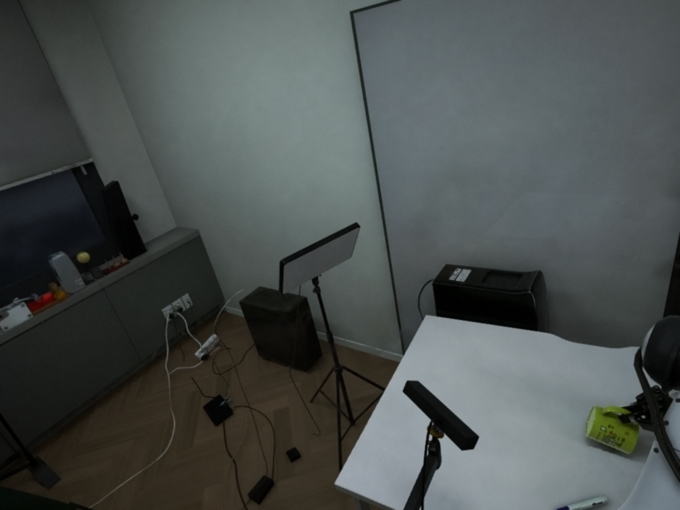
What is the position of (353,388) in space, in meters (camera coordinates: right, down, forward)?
(0.081, 0.793, 2.404)

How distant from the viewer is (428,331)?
1.616m

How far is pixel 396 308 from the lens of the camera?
2304 millimetres

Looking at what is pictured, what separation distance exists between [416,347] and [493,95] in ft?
3.258

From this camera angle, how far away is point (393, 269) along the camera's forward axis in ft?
7.170

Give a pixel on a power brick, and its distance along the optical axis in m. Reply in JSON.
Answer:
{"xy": [258, 494], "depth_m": 1.886}

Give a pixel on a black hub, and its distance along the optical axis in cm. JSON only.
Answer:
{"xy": [230, 412], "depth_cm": 238.4}

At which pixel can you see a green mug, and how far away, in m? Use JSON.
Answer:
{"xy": [605, 422], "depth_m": 1.025}

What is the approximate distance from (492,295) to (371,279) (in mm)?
825

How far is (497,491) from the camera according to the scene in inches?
40.25

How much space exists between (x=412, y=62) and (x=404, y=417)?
4.355ft

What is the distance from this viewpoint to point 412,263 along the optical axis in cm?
209.6

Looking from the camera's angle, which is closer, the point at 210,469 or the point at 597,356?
the point at 597,356

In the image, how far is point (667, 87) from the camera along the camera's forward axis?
4.032 ft

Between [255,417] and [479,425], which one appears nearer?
[479,425]

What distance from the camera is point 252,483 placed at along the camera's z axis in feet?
6.488

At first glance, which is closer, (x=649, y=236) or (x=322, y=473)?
(x=649, y=236)

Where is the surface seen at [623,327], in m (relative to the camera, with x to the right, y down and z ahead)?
(1.157, 0.294, 1.644)

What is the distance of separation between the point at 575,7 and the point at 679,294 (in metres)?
1.069

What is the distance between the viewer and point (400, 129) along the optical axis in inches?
69.96
